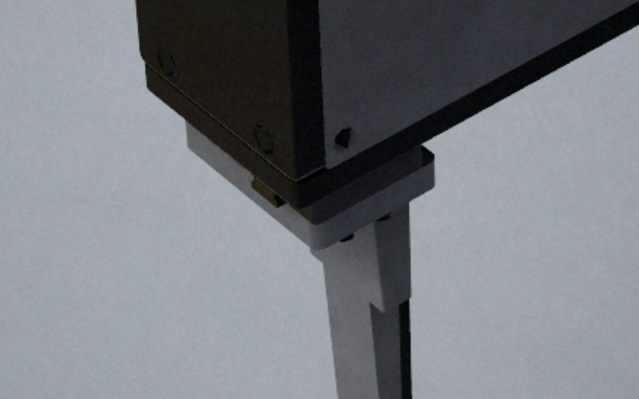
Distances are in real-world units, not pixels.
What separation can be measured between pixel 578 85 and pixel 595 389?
123mm

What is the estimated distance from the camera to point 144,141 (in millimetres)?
993

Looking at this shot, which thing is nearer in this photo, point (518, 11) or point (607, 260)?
point (518, 11)

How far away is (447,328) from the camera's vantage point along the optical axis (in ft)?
3.053

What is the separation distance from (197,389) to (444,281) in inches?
2.95

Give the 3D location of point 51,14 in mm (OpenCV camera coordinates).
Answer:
(-78, -54, 1038)

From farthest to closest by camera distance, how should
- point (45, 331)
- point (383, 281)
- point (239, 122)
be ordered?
point (45, 331) > point (383, 281) > point (239, 122)

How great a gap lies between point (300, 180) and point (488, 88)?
0.130 ft

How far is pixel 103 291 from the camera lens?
3.107 ft

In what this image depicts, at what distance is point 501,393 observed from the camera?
0.911 metres

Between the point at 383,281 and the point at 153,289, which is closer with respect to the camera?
the point at 383,281

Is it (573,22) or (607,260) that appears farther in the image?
(607,260)

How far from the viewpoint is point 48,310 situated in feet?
3.091

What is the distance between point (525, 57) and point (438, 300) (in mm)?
341

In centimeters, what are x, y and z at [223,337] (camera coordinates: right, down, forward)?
(-2.5, 3.6, 93.2)

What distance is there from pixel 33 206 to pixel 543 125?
0.470ft

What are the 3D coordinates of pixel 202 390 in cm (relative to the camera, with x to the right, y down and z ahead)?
(-3.0, 4.9, 91.7)

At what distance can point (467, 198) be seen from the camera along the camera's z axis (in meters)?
0.969

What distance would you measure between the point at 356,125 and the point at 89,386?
349 mm

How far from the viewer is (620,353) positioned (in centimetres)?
92.1

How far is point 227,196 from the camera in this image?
974 mm

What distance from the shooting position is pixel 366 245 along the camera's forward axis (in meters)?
0.624

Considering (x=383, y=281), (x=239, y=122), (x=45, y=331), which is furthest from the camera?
(x=45, y=331)
